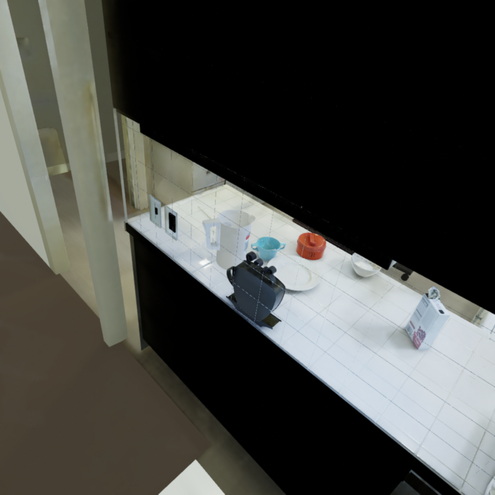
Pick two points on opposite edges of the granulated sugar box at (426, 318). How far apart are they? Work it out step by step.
Real span ≈ 10.0 cm
Endpoints: (414, 310), (441, 328)
Span in pixels = √((441 - 414)² + (328 - 310)²) = 32 px
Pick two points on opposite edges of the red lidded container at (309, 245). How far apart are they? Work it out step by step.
Real span ≈ 11.8 cm
Endpoints: (297, 241), (324, 250)
Span in pixels = √((324 - 297)² + (250 - 241)²) = 28 px
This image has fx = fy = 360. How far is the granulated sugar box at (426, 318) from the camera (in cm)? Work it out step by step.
Depth = focal length × real span / span in pixels = 360 × 10.0 / 32 = 112.5 cm
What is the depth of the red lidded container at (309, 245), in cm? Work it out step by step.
Depth = focal length × real span / span in pixels = 360 × 11.8 / 28 = 151.7 cm
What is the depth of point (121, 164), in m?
1.440
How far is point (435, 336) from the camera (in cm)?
115.8
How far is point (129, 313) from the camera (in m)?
2.396
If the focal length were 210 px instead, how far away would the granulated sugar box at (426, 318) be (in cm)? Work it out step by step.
Depth = focal length × real span / span in pixels = 210 × 10.0 / 32 = 65.6 cm
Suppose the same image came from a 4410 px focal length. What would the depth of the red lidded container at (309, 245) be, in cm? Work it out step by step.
Depth = focal length × real span / span in pixels = 4410 × 11.8 / 28 = 1858.5 cm
